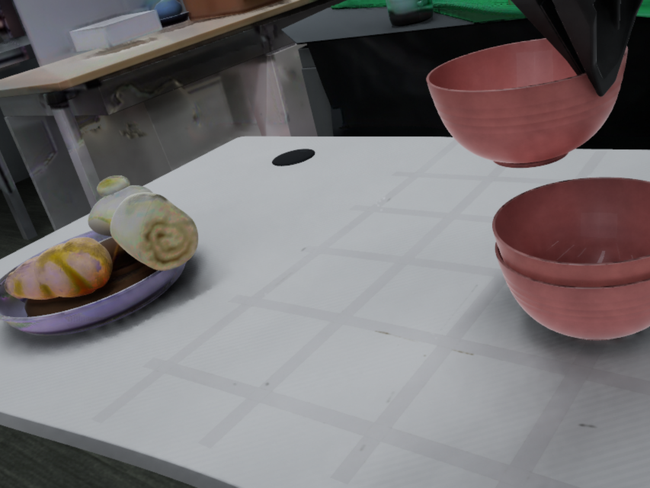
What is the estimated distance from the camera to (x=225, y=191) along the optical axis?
0.828m

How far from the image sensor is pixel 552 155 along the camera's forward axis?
0.381m

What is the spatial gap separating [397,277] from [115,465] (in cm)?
119.1

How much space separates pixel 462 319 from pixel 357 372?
87 millimetres

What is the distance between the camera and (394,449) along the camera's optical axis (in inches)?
14.26

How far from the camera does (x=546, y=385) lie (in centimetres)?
38.1

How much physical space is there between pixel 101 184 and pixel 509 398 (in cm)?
45.8

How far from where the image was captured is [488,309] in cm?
46.4

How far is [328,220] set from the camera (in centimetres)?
67.2

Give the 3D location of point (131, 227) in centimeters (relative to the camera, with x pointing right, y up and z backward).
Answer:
(-16.3, 1.4, -55.5)

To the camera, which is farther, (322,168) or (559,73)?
(322,168)

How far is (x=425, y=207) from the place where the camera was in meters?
0.649

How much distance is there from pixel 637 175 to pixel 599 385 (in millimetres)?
308

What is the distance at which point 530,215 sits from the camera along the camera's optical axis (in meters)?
0.447

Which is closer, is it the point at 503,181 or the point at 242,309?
the point at 242,309

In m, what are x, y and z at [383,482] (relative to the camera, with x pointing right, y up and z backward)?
(0.031, -0.125, -0.343)

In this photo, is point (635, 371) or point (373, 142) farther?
point (373, 142)
